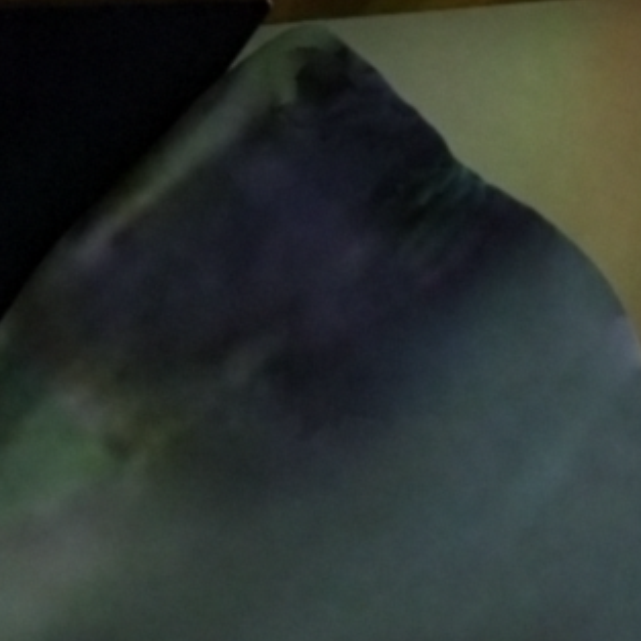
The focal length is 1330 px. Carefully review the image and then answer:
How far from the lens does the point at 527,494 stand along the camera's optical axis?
72.0 centimetres

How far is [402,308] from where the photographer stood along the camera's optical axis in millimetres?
707

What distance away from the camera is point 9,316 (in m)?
0.699

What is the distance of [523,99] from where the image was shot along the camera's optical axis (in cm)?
80.3

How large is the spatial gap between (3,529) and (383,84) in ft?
0.938

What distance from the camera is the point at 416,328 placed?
2.342ft

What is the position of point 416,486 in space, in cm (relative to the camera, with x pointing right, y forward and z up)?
(5.1, 70.0, -8.7)

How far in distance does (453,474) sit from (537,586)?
7.5cm

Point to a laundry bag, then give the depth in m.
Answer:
(433, 377), 0.717 m

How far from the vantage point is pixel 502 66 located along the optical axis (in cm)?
78.6

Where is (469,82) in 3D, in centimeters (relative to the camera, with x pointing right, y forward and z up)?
(8.9, 78.8, 14.2)

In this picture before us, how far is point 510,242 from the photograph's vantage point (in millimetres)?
709

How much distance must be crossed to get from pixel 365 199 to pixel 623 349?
201 millimetres

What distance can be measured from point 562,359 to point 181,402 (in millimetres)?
213

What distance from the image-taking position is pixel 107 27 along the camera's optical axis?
25.00 inches
